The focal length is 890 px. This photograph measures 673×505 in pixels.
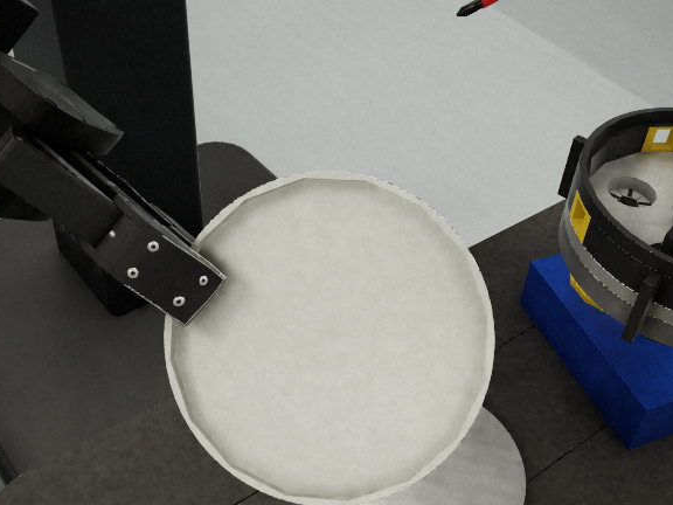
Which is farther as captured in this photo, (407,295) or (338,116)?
(338,116)

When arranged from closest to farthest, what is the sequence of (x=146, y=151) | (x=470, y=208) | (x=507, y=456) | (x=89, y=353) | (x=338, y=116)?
(x=507, y=456) → (x=146, y=151) → (x=89, y=353) → (x=470, y=208) → (x=338, y=116)

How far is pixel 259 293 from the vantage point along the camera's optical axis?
38.9 cm

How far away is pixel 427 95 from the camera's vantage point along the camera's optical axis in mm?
2047

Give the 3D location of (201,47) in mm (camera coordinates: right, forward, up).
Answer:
(-320, 2139, 488)

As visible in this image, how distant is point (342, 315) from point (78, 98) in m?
0.17

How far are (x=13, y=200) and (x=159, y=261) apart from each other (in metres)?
0.07

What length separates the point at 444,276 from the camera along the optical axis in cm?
37.6

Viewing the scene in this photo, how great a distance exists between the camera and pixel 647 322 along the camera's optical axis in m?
0.45

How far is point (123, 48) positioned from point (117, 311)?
38.5 cm

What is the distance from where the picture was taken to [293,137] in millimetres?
1897

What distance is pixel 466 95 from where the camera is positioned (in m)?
2.06

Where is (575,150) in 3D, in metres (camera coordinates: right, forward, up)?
(0.140, 0.516, 0.060)

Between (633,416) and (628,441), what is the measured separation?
2.0 cm

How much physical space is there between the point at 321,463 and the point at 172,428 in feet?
0.55

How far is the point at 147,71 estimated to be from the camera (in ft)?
3.33

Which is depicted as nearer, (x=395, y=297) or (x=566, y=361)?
(x=395, y=297)

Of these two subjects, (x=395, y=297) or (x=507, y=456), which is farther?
(x=507, y=456)

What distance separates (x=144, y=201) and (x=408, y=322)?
0.424ft

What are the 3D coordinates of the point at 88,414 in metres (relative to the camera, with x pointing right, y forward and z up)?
(-0.301, 1.097, -0.196)

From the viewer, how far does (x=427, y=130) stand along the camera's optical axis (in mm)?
1945

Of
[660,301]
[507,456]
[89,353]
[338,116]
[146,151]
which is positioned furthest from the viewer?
[338,116]

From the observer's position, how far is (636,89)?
2.12 m
